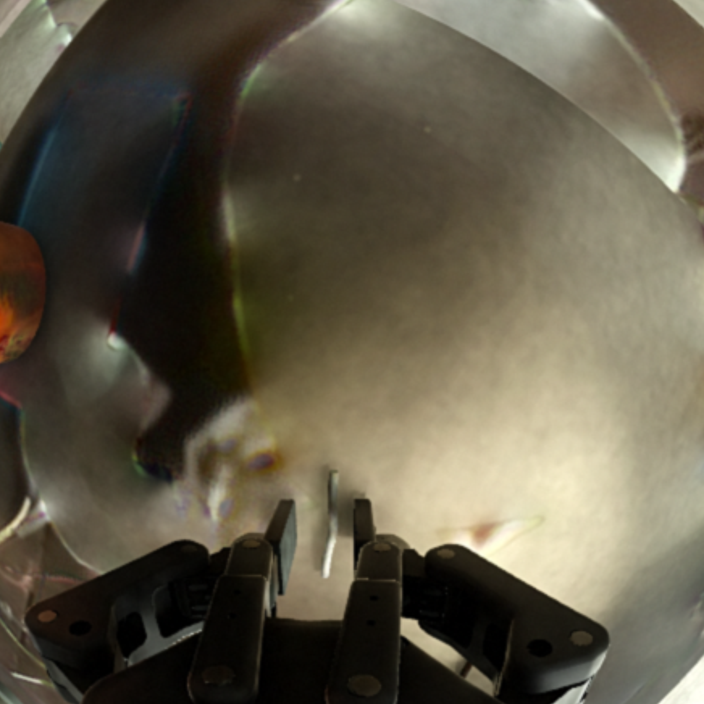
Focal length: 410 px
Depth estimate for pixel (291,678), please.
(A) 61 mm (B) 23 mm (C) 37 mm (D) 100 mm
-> A
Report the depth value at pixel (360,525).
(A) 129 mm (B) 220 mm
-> A
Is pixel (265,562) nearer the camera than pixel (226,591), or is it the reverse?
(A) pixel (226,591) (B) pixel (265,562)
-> A
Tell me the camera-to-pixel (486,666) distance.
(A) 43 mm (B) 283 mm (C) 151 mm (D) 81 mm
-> D
